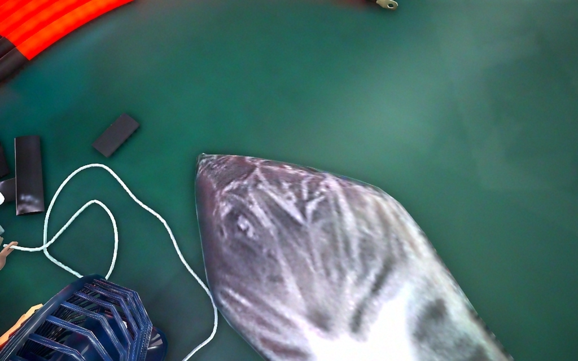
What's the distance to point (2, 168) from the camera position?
42.1 cm.

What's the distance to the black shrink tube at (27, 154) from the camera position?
41.9 cm.

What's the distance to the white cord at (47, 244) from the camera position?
38.9 cm.

